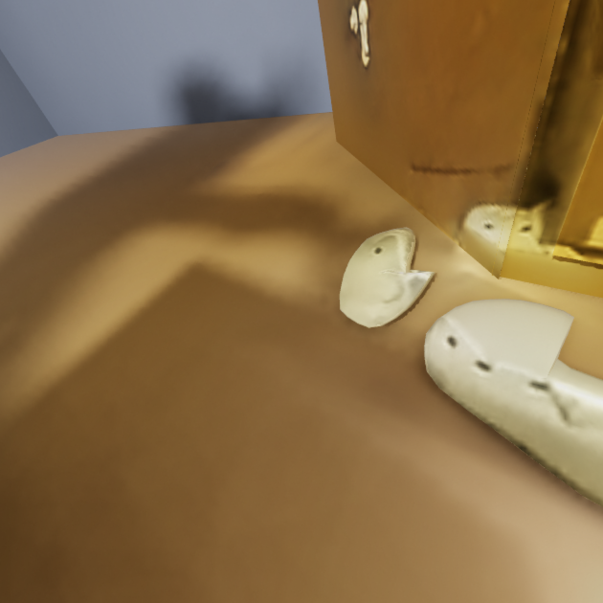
[request] Measure the straight-line distance from the point at (379,299) to the point at (503,369). (in centimetres)
[reply] 16.6
[request] Which of these is closer to the viewer: the point at (574,451) or the point at (384,250)?
[reply] point at (574,451)
[request] So is the point at (379,299) further from the camera than 90 cm, would you say?
[reply] No.
[request] What is the distance between the point at (548,346) and the point at (384,250), measured point to point (centimetres)?
[reply] 25.4
[request] distance from camera to the point at (489,353) (centimetres)?
[reply] 32.8
[request] distance camera the point at (439,348)
(in centimetres)
[reply] 35.0
[request] So how far away from us is the point at (503,369) in this picture (centimetres)?
[reply] 31.1
